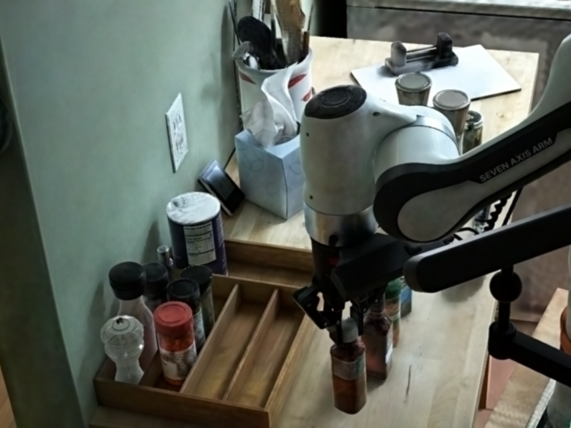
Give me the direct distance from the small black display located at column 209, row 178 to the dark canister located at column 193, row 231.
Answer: 0.24 m
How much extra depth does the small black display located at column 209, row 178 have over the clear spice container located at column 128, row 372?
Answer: 0.37 m
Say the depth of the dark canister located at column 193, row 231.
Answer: 1.80 m
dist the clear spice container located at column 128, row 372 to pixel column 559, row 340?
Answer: 0.70 m
